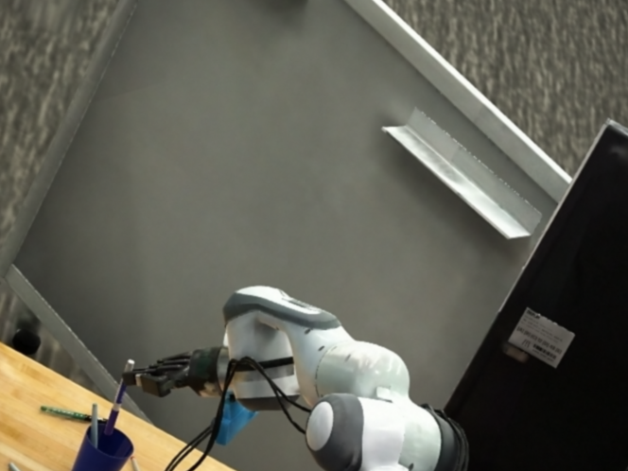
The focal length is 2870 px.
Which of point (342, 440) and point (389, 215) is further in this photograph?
point (389, 215)

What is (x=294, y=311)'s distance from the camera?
4.078 metres

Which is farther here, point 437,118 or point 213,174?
point 213,174

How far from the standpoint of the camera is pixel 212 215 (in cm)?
589.1

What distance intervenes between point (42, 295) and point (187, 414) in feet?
1.626

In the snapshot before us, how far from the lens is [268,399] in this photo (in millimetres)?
4181

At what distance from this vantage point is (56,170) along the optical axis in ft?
20.318

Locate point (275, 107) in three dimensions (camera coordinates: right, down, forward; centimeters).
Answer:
(-7.7, -25.7, 575.0)

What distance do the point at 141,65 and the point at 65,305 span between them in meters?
0.578

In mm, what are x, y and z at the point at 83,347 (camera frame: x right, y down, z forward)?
(-497, 242, 6173)

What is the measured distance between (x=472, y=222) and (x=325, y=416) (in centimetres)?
166.7

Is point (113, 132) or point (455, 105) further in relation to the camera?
point (113, 132)

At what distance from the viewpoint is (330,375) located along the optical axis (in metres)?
3.938

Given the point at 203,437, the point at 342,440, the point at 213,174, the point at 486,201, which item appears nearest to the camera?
the point at 342,440

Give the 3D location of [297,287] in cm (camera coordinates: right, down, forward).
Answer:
(-3.3, 10.3, 574.5)

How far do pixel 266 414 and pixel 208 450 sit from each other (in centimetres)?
158.9

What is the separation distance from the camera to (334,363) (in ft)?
12.925

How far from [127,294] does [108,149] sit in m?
0.310

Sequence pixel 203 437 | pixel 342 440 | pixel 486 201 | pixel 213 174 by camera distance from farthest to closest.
pixel 213 174
pixel 486 201
pixel 203 437
pixel 342 440

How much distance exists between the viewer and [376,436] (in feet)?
12.506

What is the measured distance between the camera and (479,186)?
5.413 metres

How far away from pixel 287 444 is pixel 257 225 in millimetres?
448

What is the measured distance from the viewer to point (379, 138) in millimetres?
5572
